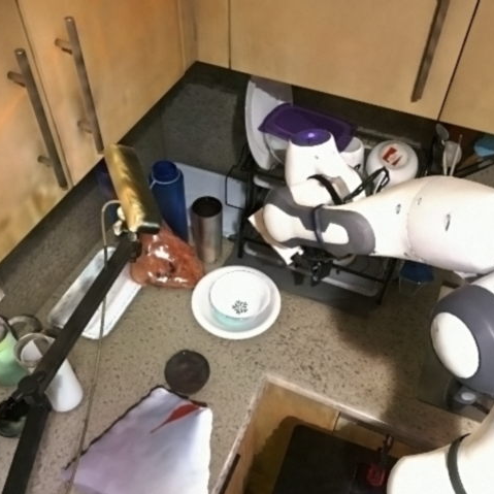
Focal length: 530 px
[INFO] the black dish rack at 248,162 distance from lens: 127 centimeters.
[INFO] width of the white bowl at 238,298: 14 centimeters.
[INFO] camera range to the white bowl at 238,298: 139 centimeters.
